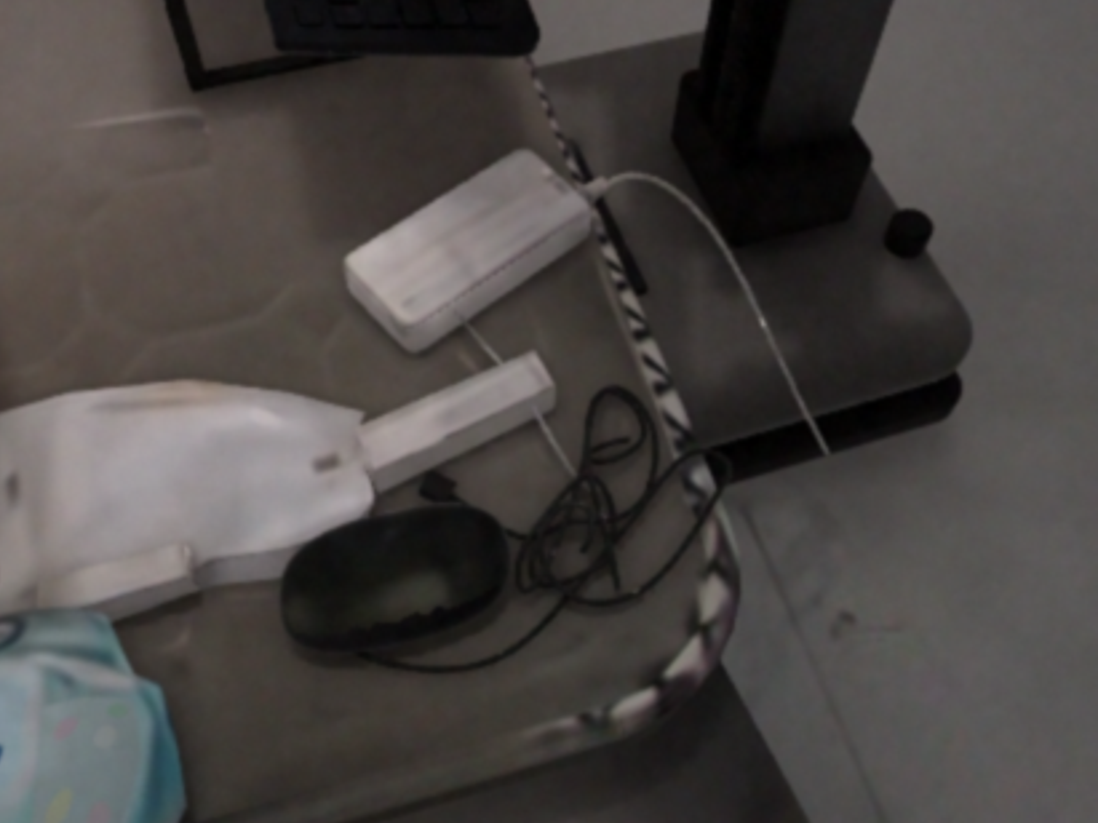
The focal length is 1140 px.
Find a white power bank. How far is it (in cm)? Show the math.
Position in the image: (396, 276)
Opposite edges: (449, 192), (515, 288)
Apparent span = √((515 - 449)² + (288 - 192)²) = 116 px
Actual span ≈ 7.4 cm
Distance from the camera = focal length × actual span / apparent span = 1140 × 7.4 / 116 = 72.7 cm
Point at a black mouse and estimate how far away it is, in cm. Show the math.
Position in the image: (391, 559)
Opposite edges: (278, 605), (509, 551)
Apparent span = √((509 - 278)² + (605 - 551)²) = 237 px
Actual span ≈ 11.8 cm
Distance from the camera = focal length × actual span / apparent span = 1140 × 11.8 / 237 = 56.8 cm
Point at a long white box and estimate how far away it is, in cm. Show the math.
Position in the image: (426, 444)
Opposite edges: (363, 461), (550, 376)
Apparent span = √((550 - 363)² + (461 - 376)²) = 205 px
Actual span ≈ 11.4 cm
Distance from the camera = focal length × actual span / apparent span = 1140 × 11.4 / 205 = 63.4 cm
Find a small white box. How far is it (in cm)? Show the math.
Position in the image: (116, 589)
Opposite edges: (37, 604), (192, 566)
Apparent span = √((192 - 37)² + (604 - 566)²) = 160 px
Actual span ≈ 7.5 cm
Distance from the camera = focal length × actual span / apparent span = 1140 × 7.5 / 160 = 53.4 cm
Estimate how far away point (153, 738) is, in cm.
52.4
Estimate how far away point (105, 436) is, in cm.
62.3
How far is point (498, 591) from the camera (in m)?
0.58
